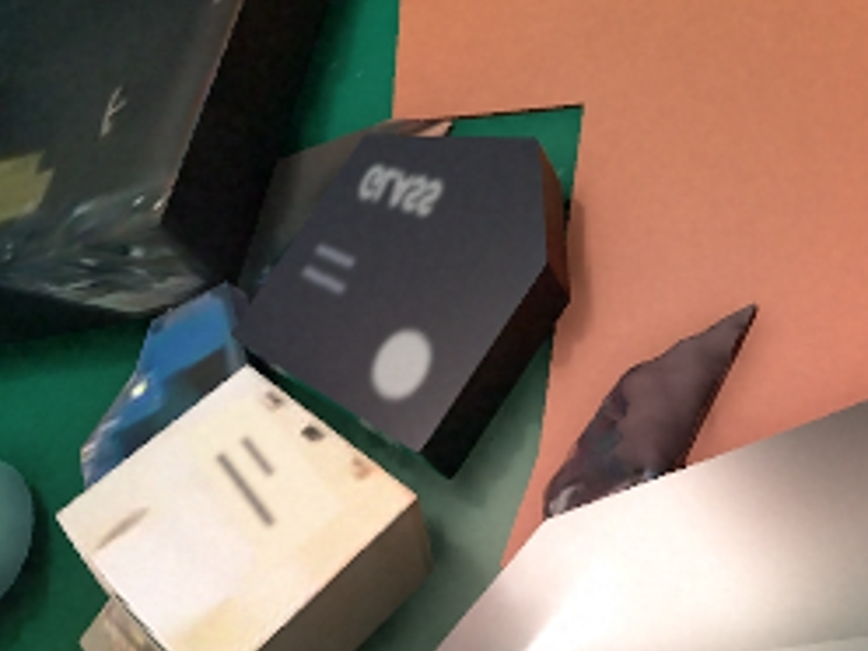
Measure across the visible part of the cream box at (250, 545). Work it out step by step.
True size: about 5.8 cm
Endpoints: (145, 636), (360, 452)
Size in the image = sqrt((360 - 145)^2 + (636 - 452)^2) = 283 px
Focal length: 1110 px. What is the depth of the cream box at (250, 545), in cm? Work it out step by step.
Distance from the camera = focal length * true size / size in the image = 1110 * 5.8 / 283 = 22.7 cm
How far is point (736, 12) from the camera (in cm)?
29.0
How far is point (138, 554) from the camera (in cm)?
23.4
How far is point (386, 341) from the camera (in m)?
0.259
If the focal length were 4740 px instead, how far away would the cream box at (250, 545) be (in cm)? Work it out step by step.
Distance from the camera = focal length * true size / size in the image = 4740 * 5.8 / 283 = 97.1 cm
